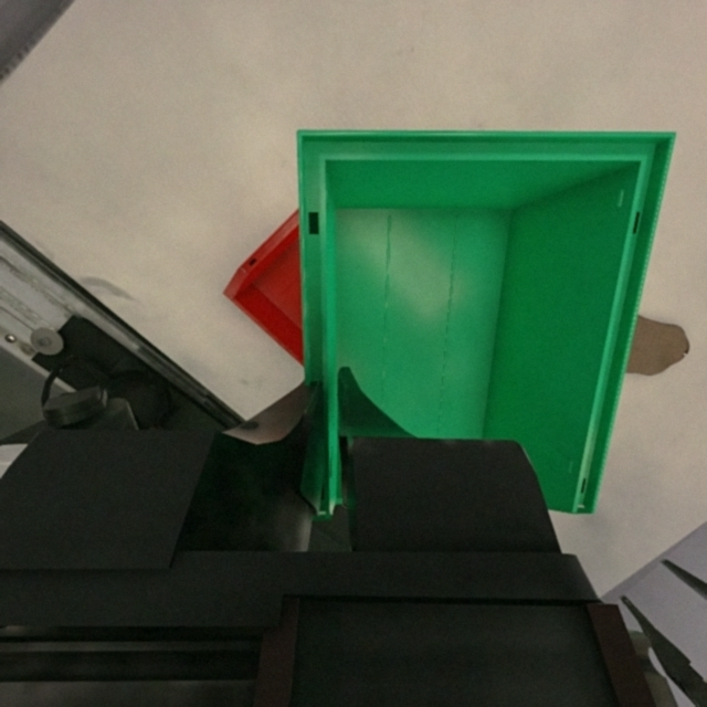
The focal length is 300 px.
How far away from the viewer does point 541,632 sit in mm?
25

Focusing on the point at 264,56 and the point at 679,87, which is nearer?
the point at 264,56

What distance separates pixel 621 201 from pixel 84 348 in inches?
17.05

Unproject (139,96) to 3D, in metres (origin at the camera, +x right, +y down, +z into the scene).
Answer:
(-0.190, -0.229, 0.268)

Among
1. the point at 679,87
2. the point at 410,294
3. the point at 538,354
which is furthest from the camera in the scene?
the point at 679,87

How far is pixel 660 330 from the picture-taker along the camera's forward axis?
1.342ft

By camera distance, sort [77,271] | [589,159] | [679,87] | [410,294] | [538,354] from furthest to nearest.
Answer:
[679,87] → [77,271] → [410,294] → [538,354] → [589,159]

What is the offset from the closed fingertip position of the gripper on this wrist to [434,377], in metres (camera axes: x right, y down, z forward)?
(0.062, 0.011, 0.047)

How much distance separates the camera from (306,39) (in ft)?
0.90

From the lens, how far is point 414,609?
0.03 meters

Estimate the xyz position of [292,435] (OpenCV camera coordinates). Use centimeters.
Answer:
(-1.5, 2.0, 7.3)

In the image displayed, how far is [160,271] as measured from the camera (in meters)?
0.31

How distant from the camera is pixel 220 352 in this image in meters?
0.34

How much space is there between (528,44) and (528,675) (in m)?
0.46

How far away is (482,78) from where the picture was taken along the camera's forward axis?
0.30 m

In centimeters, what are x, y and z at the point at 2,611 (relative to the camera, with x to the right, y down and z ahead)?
(-3.0, 2.2, 2.6)

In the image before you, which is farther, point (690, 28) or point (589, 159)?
point (690, 28)

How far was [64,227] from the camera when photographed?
0.29 m

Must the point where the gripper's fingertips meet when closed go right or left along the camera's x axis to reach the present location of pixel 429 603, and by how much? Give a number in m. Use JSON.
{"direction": "right", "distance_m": 0.017}

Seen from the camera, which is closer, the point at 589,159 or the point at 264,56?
the point at 589,159

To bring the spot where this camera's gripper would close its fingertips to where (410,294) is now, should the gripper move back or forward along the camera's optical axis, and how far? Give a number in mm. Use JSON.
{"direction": "forward", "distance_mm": 33}

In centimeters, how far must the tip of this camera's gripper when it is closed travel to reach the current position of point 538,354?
10.1

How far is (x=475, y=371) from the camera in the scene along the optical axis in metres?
0.19

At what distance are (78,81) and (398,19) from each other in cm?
28.9

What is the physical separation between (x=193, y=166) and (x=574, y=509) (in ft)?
1.26

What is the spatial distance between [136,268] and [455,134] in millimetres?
332

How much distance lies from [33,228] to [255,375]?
9.71 inches
